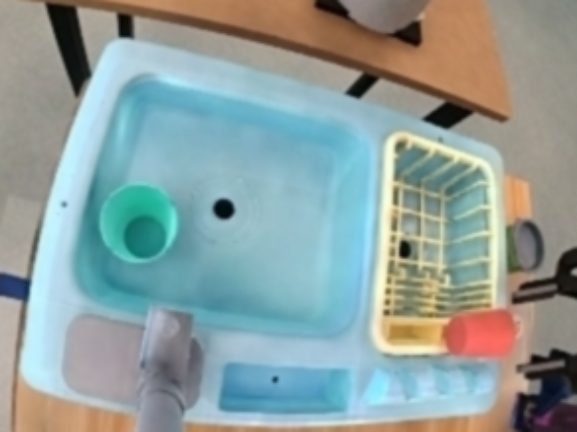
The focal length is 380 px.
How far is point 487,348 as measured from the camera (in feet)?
0.832

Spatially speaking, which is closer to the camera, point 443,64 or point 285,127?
point 285,127

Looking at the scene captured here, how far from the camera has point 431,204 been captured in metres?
0.379

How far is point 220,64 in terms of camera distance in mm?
275

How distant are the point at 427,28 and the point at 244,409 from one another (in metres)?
0.584

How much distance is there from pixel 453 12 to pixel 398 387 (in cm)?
62.5

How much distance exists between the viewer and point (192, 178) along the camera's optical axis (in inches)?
12.10

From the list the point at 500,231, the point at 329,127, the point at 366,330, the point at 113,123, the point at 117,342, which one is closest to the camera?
the point at 117,342

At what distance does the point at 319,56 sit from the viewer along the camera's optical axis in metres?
0.464

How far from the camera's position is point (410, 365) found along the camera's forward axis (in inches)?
10.77

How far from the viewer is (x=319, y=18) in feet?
1.509

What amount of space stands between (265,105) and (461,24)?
0.501 meters

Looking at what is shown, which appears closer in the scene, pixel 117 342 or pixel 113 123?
pixel 117 342

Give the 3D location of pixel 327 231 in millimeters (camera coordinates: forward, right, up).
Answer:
(334, 34, -14)

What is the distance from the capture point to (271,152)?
334 millimetres

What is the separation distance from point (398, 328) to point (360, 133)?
0.174 metres

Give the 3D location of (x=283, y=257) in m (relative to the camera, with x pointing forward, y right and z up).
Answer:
(0.319, -0.004, -0.035)
